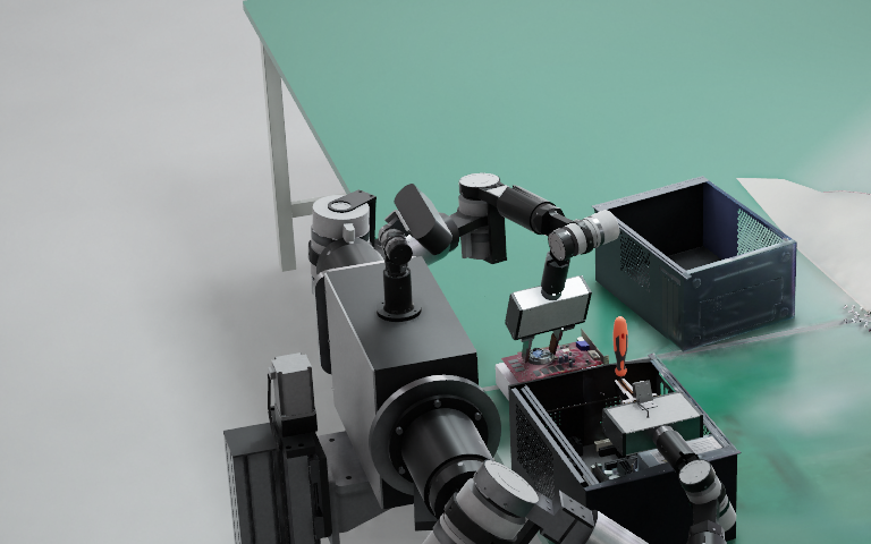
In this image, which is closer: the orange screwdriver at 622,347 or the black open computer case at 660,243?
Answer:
the orange screwdriver
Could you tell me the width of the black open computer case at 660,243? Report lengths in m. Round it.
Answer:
about 0.4 meters
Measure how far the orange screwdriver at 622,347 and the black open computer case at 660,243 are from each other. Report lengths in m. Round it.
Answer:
about 0.9 meters
